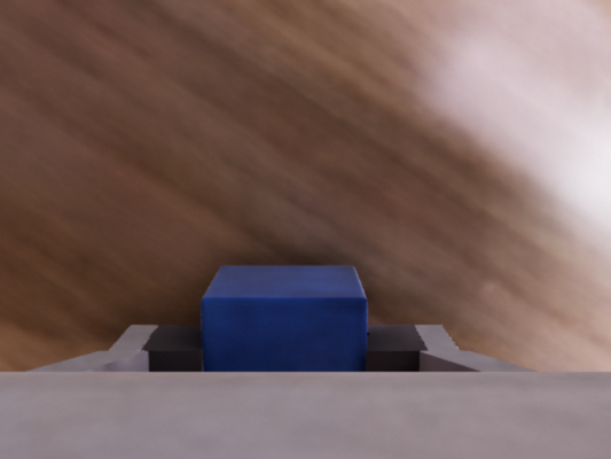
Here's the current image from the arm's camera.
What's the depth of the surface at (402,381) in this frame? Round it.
0.07 m
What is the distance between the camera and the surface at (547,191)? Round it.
0.14 m
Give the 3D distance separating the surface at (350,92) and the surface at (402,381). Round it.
0.08 m
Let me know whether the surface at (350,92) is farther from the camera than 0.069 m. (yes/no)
Yes
